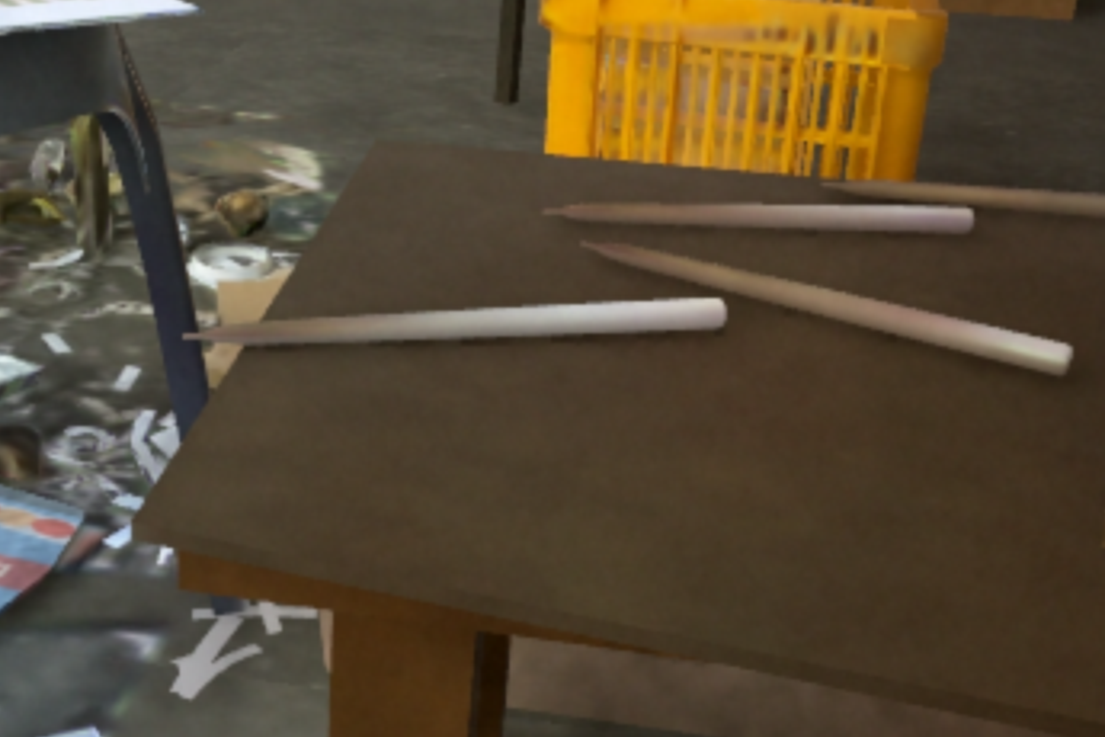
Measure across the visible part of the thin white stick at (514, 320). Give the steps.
Physical span ≈ 20.6 cm
Edge pixels: (183, 335), (726, 312)
Span in the image = sqrt((726 - 183)^2 + (335 - 312)^2) = 543 px
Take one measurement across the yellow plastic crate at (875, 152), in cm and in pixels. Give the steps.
Physical span ≈ 30.6 cm
Edge pixels: (551, 30), (941, 61)
Span in the image = sqrt((941 - 551)^2 + (61 - 30)^2) = 391 px
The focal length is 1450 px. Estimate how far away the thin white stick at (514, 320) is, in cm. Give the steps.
Distance from the camera = focal length * physical span / span in the image = 1450 * 20.6 / 543 = 55.0 cm
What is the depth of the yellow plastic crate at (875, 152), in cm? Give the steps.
Distance from the camera = focal length * physical span / span in the image = 1450 * 30.6 / 391 = 113.5 cm
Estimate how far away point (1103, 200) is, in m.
0.696
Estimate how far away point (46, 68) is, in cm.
72.1
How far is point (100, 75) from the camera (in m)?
0.762
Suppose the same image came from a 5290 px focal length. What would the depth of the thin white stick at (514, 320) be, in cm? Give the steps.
Distance from the camera = focal length * physical span / span in the image = 5290 * 20.6 / 543 = 200.7 cm
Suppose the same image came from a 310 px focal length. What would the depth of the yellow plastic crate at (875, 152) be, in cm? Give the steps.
Distance from the camera = focal length * physical span / span in the image = 310 * 30.6 / 391 = 24.3 cm
